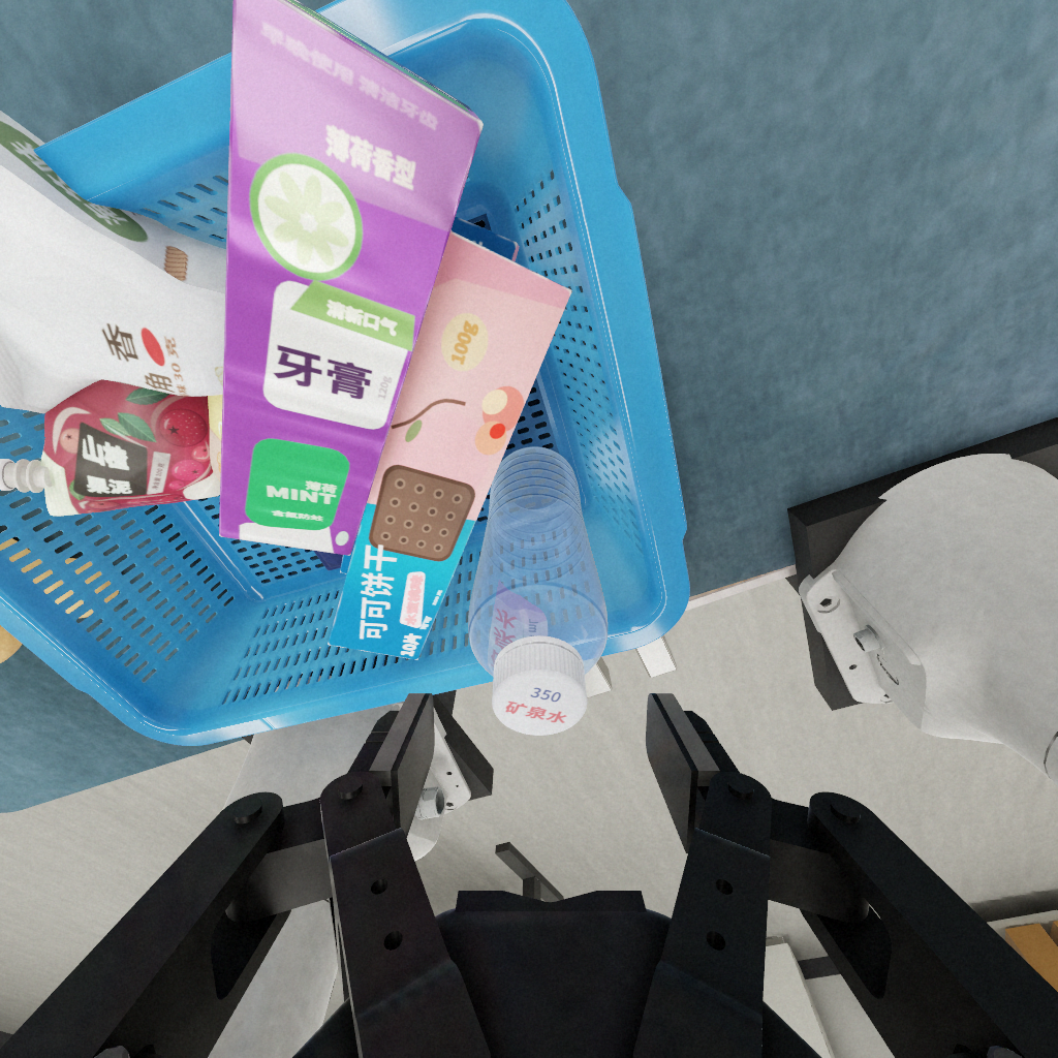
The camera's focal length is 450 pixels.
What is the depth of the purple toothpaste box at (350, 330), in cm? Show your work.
Actual span ≈ 17.2 cm
Edge pixels: (345, 554), (358, 38)
Span in pixels = sqrt((358 - 345)^2 + (554 - 38)^2) = 516 px
Depth = focal length * actual span / span in pixels = 450 * 17.2 / 516 = 15.0 cm
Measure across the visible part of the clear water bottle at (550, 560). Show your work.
Actual span ≈ 5.1 cm
Edge pixels: (478, 562), (593, 559)
Span in pixels = sqrt((593 - 478)^2 + (562 - 559)^2) = 115 px
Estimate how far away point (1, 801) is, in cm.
51.4
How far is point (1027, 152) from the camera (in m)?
0.22
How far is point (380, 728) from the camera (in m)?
0.13
